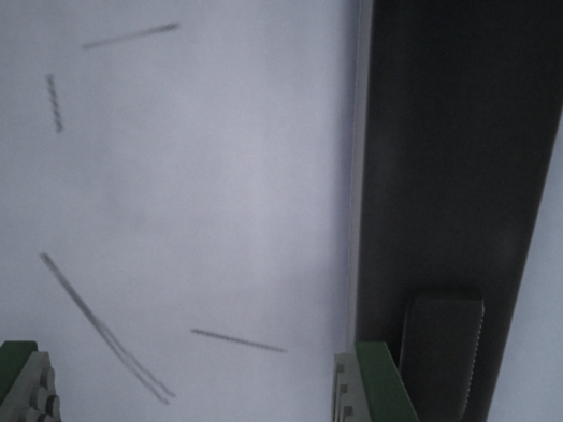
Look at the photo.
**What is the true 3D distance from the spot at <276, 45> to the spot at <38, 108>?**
4.2cm

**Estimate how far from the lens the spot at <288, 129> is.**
10.0cm

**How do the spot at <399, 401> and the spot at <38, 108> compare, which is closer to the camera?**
the spot at <399, 401>

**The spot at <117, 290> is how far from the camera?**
11.2cm

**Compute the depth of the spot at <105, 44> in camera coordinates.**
9.4cm

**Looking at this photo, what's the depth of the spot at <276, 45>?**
9.5cm

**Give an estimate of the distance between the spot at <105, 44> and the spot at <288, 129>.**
3.3cm

